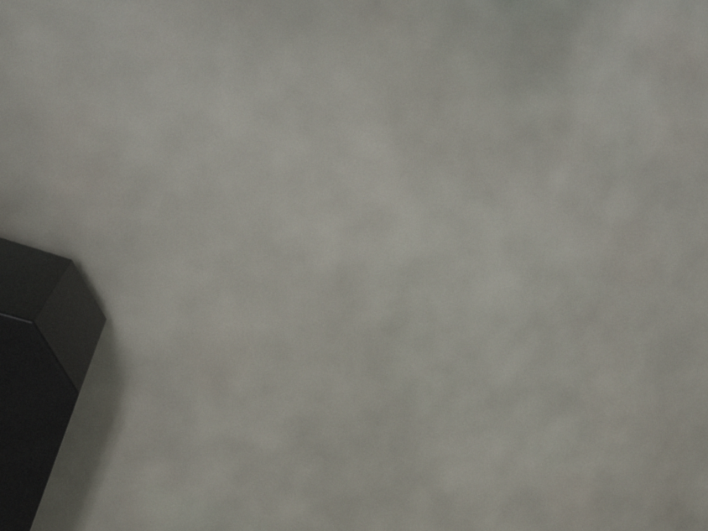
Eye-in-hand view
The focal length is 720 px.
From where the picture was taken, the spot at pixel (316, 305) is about 1.016 meters away.
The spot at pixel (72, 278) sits 0.869 meters from the camera.
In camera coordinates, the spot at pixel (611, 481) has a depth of 1.209 meters.
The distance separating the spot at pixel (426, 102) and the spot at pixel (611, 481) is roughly 0.716 meters.
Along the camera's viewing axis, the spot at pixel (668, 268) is 1.109 meters out.
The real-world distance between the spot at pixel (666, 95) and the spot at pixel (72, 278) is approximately 0.842 meters.
